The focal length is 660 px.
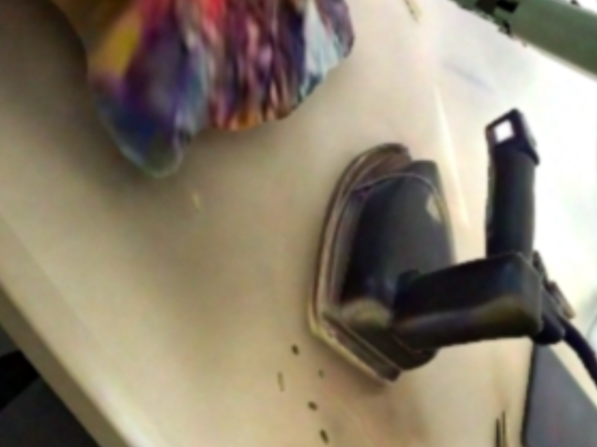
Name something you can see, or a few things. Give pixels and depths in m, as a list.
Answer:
- dark tablet [557,409]: 0.636 m
- light wooden ruler [411,5]: 0.672 m
- black steam iron [379,311]: 0.416 m

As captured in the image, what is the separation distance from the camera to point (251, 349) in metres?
0.393

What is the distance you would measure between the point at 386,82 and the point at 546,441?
36.2 cm

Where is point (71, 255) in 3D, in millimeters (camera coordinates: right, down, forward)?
(-110, 15, 329)

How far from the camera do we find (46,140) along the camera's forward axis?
0.337 meters

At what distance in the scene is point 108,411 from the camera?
31.9 cm

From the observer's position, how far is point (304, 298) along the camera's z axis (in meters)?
0.439

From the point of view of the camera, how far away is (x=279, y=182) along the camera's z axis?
45.3 cm

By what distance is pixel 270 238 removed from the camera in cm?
43.2

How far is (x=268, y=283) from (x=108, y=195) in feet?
0.383

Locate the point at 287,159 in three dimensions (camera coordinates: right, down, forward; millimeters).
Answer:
(-7, -46, 467)

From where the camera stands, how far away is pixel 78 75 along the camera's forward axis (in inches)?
14.25

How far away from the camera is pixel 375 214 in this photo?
0.465 metres

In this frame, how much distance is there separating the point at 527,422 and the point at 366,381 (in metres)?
0.217
